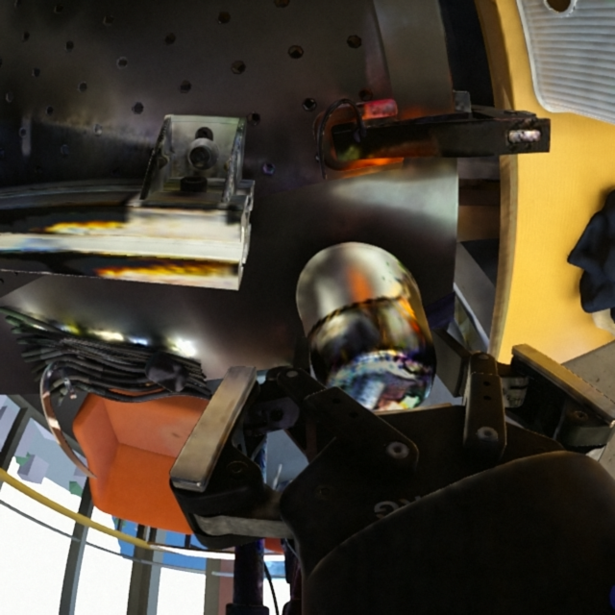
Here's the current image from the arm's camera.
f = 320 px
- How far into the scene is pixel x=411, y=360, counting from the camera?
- Approximately 0.13 m.
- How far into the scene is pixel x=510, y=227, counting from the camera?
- Approximately 0.29 m.
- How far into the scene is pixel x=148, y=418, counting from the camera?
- Approximately 1.08 m.
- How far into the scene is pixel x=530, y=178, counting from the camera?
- Approximately 0.24 m.
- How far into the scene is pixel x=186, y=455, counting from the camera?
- Approximately 0.07 m.
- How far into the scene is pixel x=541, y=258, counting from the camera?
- Approximately 0.30 m.
